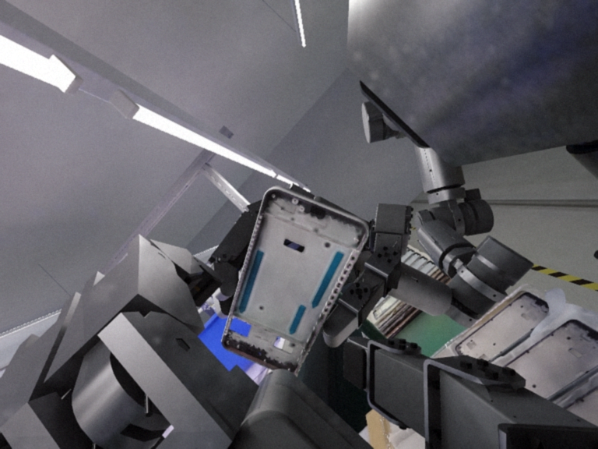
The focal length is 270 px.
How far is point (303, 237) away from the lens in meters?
0.198

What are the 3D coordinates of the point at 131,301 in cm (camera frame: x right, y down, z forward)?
(-3.8, 1.7, 6.1)

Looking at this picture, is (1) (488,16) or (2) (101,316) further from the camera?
(1) (488,16)

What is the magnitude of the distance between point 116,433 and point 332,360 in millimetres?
1565

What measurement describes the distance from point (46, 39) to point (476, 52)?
1.602ft

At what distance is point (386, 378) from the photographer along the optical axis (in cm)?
14.2

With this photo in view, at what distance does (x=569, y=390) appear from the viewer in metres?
0.340

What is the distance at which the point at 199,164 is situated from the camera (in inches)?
44.19

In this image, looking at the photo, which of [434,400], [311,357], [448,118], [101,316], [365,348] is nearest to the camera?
[101,316]

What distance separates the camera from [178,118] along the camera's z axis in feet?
2.054

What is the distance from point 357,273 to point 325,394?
1133 mm

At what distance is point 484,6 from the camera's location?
0.159 metres

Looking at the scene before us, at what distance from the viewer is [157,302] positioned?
2.60 inches

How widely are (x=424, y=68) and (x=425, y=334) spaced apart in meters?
0.991

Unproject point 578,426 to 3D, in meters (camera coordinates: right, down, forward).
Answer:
(0.079, 0.057, 0.077)

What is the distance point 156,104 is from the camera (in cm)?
55.0

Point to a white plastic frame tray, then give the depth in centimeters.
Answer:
(566, 310), 41.0 centimeters

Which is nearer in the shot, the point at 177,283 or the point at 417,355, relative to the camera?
the point at 177,283
